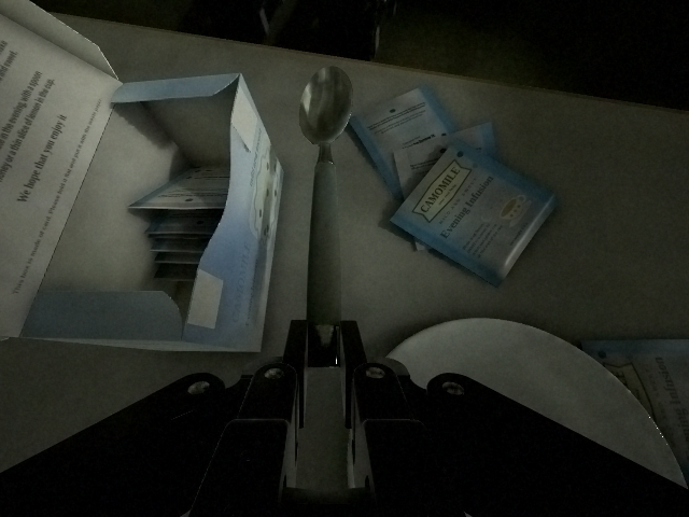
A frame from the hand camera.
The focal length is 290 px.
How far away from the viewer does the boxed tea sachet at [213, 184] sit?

Roughly 16.6 cm from the viewpoint.

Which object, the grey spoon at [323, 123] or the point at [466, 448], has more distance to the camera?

The farther one is the grey spoon at [323, 123].

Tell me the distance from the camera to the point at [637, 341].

Roughly 16.5 cm.

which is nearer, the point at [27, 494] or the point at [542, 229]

The point at [27, 494] is nearer the lens.

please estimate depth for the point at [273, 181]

19.3 cm or so.

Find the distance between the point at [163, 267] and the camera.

Estimated at 17.0 cm.

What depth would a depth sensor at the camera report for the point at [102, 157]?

It's 13.2 cm away.

